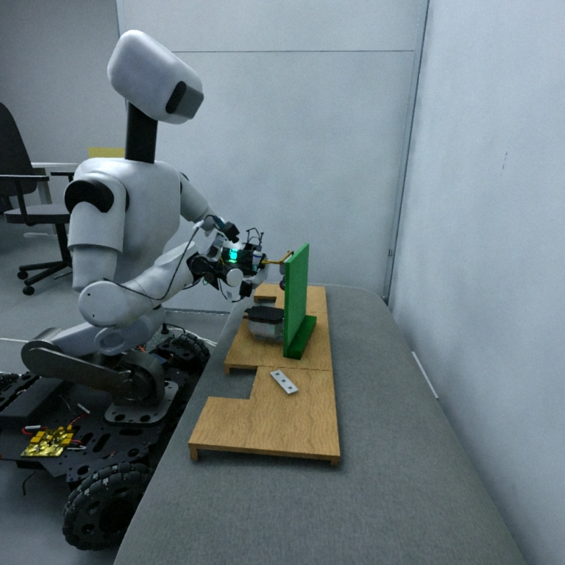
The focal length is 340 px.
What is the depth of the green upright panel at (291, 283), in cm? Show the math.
Physical size ≈ 26.6 cm
Edge pixels: (271, 341), (306, 242)
Size in the image = √((306 − 271)² + (341 − 242)²) = 105 px
Depth = focal length × physical size / size in the image = 340 × 26.6 / 105 = 86.1 cm
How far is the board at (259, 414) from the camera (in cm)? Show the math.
Physical size ≈ 24.5 cm
Edge pixels: (201, 412), (336, 417)
Size in the image = √((336 − 201)² + (417 − 412)²) = 135 px
Depth = focal length × physical size / size in the image = 340 × 24.5 / 135 = 61.7 cm
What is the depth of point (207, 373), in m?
0.820
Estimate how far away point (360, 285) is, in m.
1.570
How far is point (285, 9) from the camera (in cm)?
126.8
